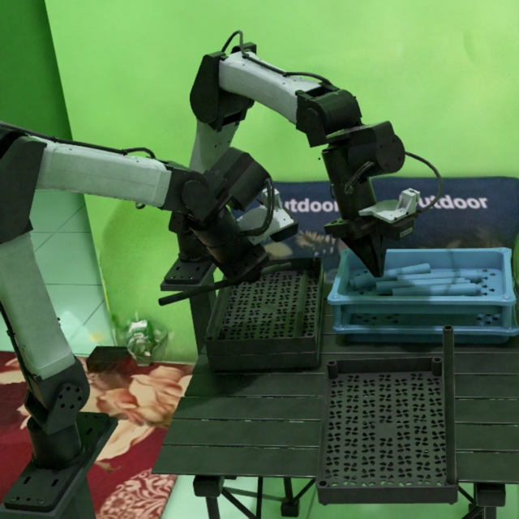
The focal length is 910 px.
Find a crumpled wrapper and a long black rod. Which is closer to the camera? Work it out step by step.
Crumpled wrapper: at (148, 330), depth: about 238.5 cm
Long black rod: at (449, 433), depth: about 105.0 cm
Compare the depths: 105.0 < 238.5
Answer: long black rod
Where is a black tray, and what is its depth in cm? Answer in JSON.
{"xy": [379, 367], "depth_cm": 134.3}
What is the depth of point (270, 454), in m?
1.21
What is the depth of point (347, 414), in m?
1.26
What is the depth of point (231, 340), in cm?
137.9
